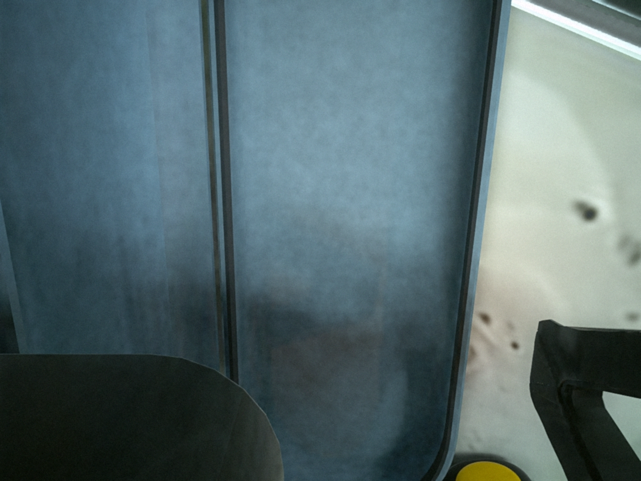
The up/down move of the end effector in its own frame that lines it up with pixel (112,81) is 5.3 cm up.
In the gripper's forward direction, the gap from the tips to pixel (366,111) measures 3.1 cm.
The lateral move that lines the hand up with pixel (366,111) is 1.4 cm to the right.
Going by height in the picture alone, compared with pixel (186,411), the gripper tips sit higher.
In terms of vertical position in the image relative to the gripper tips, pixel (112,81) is further up.
